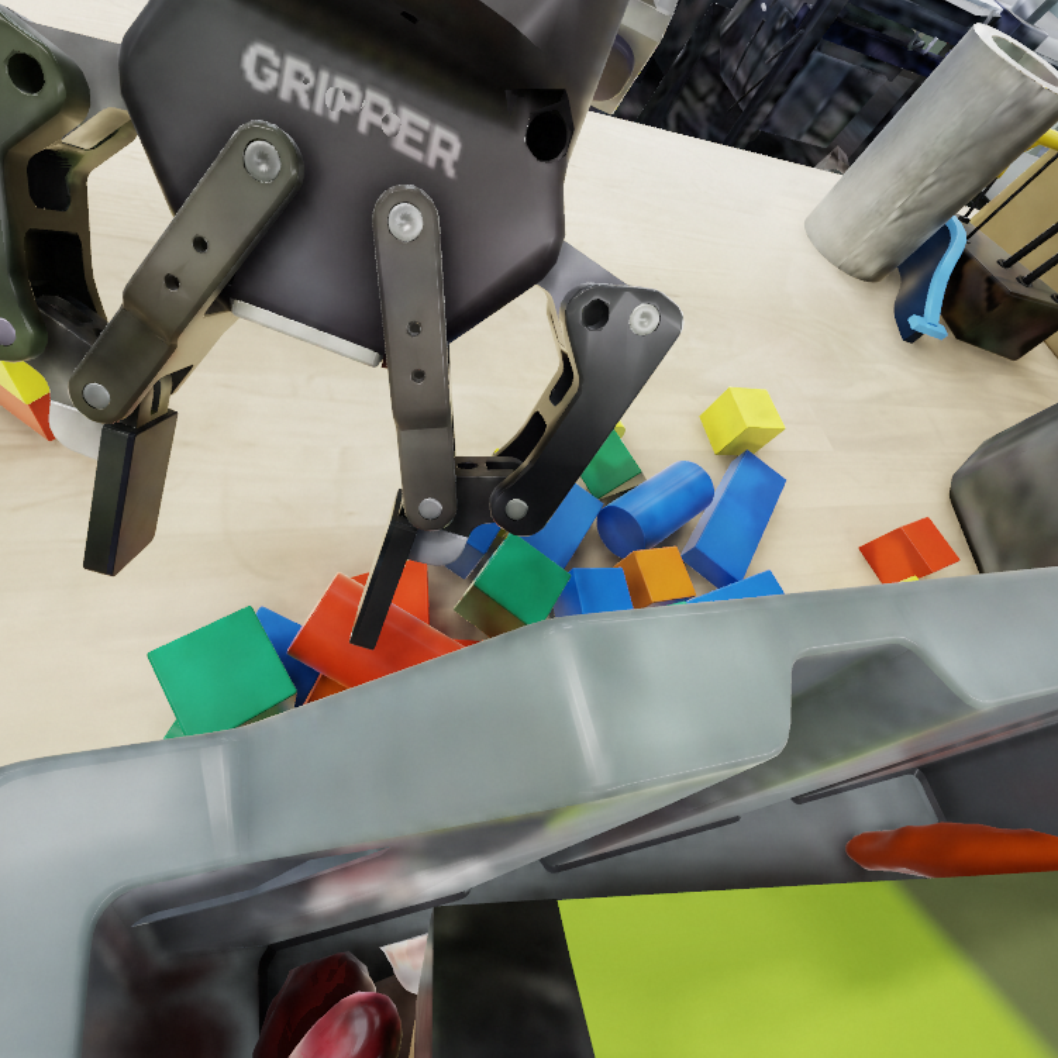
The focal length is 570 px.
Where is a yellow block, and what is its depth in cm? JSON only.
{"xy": [754, 414], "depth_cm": 33.2}
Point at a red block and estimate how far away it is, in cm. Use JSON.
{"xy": [919, 558], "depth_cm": 32.1}
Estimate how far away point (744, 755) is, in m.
0.067
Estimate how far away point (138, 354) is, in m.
0.113
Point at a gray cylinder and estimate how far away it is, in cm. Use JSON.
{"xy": [924, 162], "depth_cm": 44.3}
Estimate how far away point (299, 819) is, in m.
0.083
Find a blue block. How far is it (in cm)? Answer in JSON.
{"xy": [743, 486], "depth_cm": 32.2}
